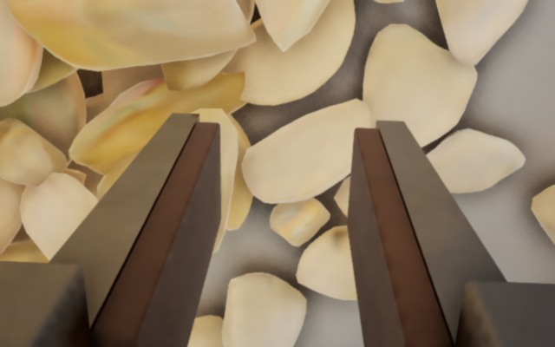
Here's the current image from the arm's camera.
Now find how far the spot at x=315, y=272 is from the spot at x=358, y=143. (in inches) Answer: 3.9 in
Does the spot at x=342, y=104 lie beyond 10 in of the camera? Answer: no
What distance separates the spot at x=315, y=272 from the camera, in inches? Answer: 6.8 in
